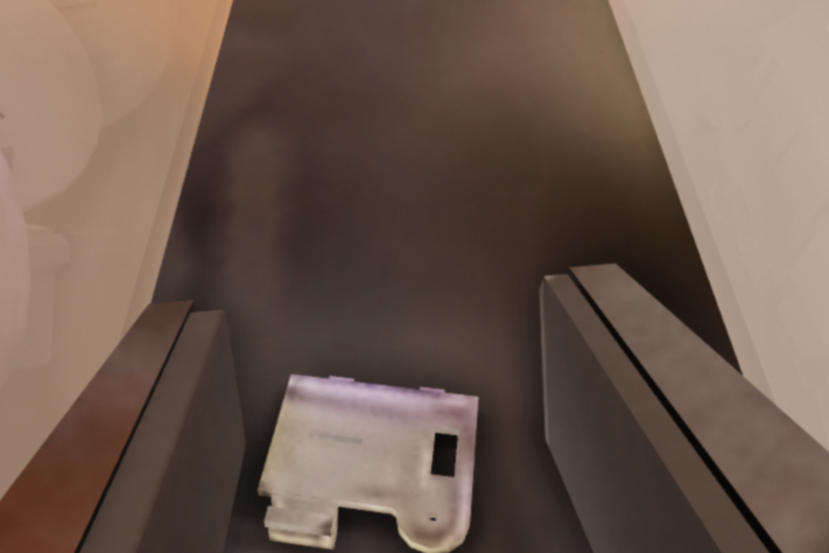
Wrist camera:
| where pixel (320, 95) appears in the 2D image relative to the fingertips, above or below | Above. |
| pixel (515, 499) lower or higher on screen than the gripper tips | Lower. |
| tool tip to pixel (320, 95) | 2.2 inches. |
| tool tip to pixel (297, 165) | 1.7 inches. |
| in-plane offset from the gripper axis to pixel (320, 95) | Left by 0.3 inches and up by 0.7 inches. |
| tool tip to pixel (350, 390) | 0.5 inches. |
